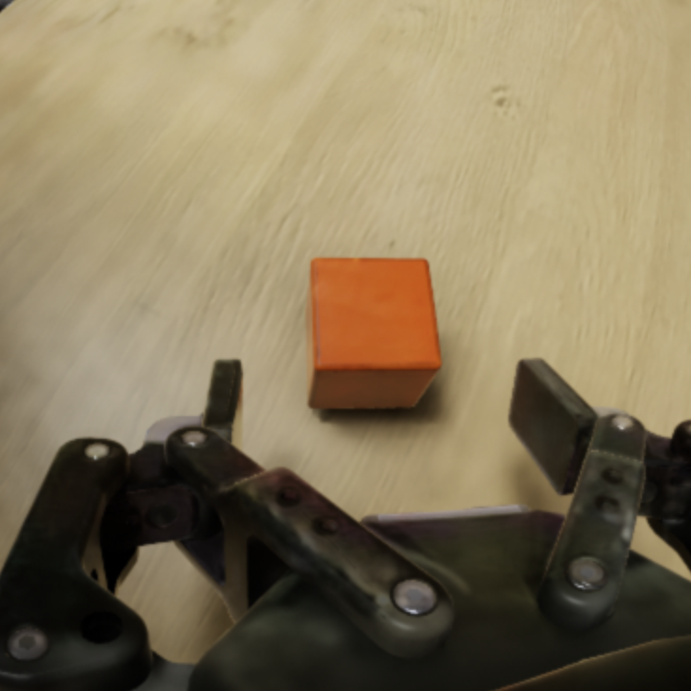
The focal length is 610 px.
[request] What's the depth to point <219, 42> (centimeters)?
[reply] 28.7
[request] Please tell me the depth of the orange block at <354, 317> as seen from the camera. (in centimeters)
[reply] 18.7
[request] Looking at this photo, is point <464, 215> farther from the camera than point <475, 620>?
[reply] Yes
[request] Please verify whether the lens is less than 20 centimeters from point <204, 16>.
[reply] No
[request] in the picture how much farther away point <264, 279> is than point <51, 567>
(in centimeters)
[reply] 15.7
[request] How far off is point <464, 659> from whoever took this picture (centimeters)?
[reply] 7.3
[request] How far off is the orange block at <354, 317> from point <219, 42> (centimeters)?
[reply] 19.2
